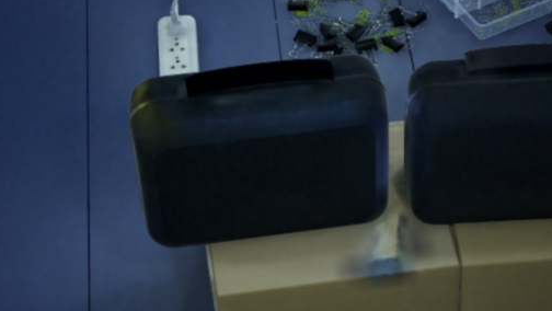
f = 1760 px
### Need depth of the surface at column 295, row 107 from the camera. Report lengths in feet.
7.0 ft

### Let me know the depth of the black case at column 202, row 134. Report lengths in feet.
6.9 ft

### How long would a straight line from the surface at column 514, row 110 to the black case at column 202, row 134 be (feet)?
1.2 ft

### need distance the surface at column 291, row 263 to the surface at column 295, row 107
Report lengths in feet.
0.7 ft

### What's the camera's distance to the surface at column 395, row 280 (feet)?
7.2 ft

